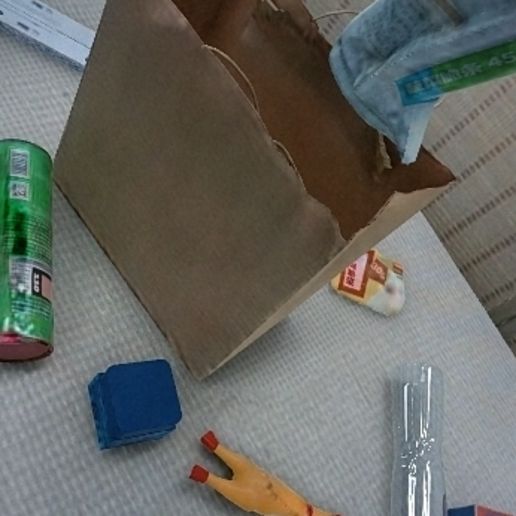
[request] Give me the width of the blue cube at pixel (131, 394), please. Give it in cm. Roughly is fine.
[reply] Somewhere near 8 centimetres.
[request] Depth to the blue cube at pixel (131, 394), please. Give it in cm. Roughly is fine.
[reply] The blue cube at pixel (131, 394) sits about 54 centimetres away.
[request] Let me know the depth of the green chip can at pixel (14, 282). Give it in cm. Roughly is fine.
[reply] It's 53 centimetres away.
